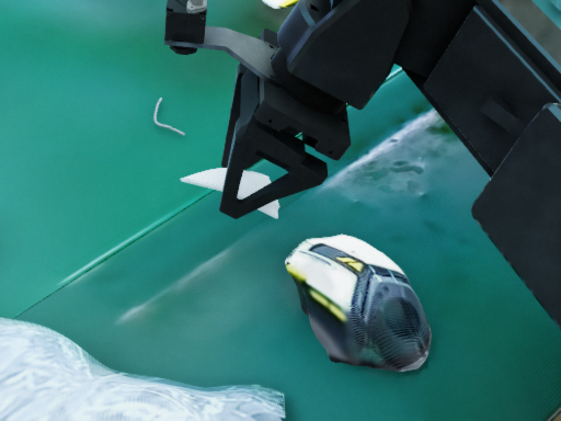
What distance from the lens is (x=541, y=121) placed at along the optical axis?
55.8 cm

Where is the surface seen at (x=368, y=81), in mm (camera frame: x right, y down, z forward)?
(55, -80, 674)

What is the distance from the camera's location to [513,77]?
0.62 m

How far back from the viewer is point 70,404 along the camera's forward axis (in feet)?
2.12

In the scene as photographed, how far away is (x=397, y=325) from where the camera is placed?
0.73 metres

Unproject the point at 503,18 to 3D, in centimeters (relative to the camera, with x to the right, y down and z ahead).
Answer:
(13.0, -11.2, 63.3)

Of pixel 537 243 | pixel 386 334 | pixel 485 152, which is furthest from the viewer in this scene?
pixel 386 334

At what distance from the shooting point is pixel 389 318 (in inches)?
28.60

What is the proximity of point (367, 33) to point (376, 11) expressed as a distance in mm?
15

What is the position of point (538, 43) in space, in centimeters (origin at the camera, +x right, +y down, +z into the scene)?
(14.6, -9.5, 61.5)

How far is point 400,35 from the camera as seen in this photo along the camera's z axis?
65.5 centimetres

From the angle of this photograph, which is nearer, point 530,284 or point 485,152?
point 530,284

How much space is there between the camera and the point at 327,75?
671 millimetres

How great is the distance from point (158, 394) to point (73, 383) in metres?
0.05

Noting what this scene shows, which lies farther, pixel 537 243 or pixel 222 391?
pixel 222 391

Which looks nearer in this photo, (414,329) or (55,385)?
(55,385)

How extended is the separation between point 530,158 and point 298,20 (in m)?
0.19

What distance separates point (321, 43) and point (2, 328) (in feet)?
0.88

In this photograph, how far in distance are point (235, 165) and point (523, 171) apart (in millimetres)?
210

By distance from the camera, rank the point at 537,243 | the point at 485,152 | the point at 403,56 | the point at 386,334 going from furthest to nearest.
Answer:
the point at 386,334 → the point at 403,56 → the point at 485,152 → the point at 537,243

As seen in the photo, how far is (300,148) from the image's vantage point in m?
0.70

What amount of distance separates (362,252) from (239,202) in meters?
0.10

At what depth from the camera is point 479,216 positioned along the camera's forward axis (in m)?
0.59
